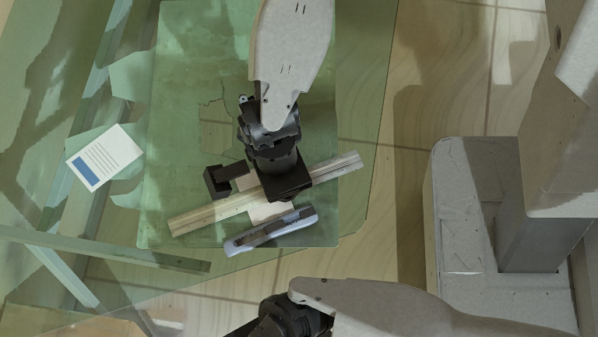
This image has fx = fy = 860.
Query: How far do you reckon the ruler at <232, 207> is from the surface at <161, 103>, in meters? Format: JSON
Result: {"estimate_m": 0.22}
Query: In the actual world, the surface at <134, 316> is how far from the white printed paper at <103, 150>, in meters? Format: JSON
Result: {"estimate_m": 0.75}
Query: How far does the utility knife at <244, 239> sit from the white card at <265, 215>, in meters? Format: JSON
Result: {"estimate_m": 0.05}
Query: Estimate how far from the lens the utility knife at <244, 239> is. [meters] Format: JSON
Result: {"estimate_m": 1.26}
